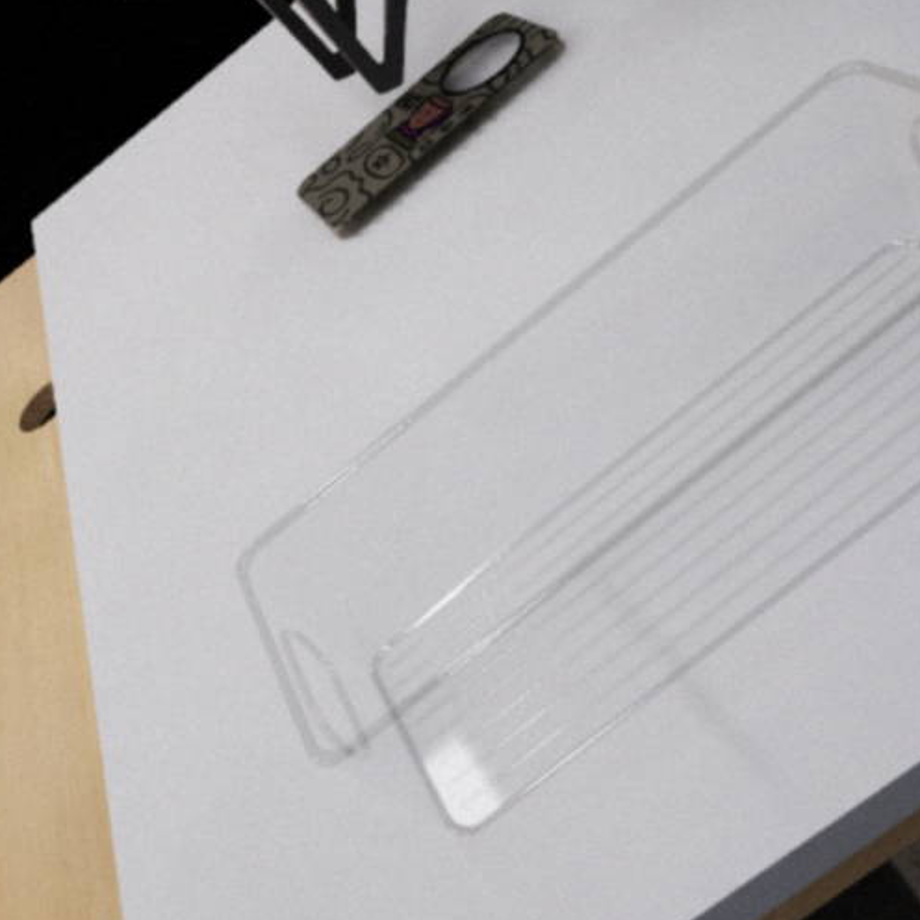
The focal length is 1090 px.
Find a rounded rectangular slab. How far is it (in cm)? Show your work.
Location: (358, 166)
Edge pixels: (317, 218), (541, 24)
Span in pixels = sqrt((541 - 317)**2 + (218 - 24)**2) = 296 px
Real span ~ 16.6 cm
Distance from the camera = focal length * real span / span in pixels = 1090 * 16.6 / 296 = 61.1 cm
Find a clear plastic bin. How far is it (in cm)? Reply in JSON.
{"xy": [664, 477], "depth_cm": 37.9}
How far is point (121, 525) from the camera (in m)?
0.562
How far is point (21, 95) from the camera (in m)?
1.619
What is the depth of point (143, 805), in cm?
42.8
